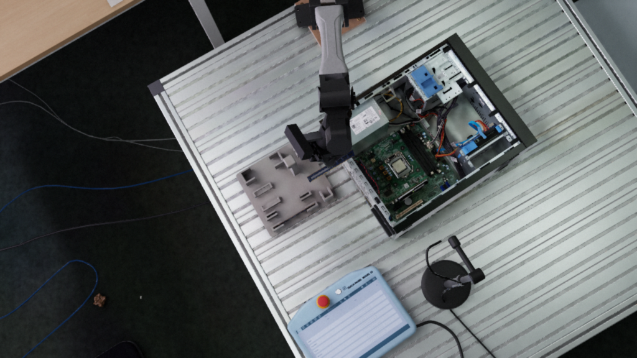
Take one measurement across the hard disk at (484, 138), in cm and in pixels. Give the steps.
Real size: about 11.6 cm
Edges: (464, 152), (500, 128)
Size in pixels = sqrt((500 - 464)^2 + (152 - 128)^2) = 43 px
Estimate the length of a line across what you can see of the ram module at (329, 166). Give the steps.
Real size: about 13.3 cm
Edges: (308, 179), (353, 152)
Size in pixels = sqrt((353 - 308)^2 + (179 - 152)^2) = 52 px
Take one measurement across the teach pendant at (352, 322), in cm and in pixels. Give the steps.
Real size: about 28.9 cm
Edges: (305, 355), (394, 293)
Size in pixels = sqrt((394 - 305)^2 + (355 - 293)^2) = 108 px
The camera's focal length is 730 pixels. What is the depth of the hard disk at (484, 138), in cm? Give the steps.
Depth = focal length * real size / size in pixels = 730 * 11.6 / 43 = 196.9 cm
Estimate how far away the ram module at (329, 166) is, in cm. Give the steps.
Depth = focal length * real size / size in pixels = 730 * 13.3 / 52 = 186.7 cm
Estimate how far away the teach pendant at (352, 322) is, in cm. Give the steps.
Depth = focal length * real size / size in pixels = 730 * 28.9 / 108 = 195.3 cm
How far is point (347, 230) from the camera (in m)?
2.037
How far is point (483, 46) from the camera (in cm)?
210.3
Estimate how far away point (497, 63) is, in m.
2.102
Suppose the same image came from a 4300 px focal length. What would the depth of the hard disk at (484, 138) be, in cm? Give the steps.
Depth = focal length * real size / size in pixels = 4300 * 11.6 / 43 = 1160.0 cm
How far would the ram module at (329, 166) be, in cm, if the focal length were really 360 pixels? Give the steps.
Depth = focal length * real size / size in pixels = 360 * 13.3 / 52 = 92.1 cm
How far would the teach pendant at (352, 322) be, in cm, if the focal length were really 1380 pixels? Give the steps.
Depth = focal length * real size / size in pixels = 1380 * 28.9 / 108 = 369.3 cm
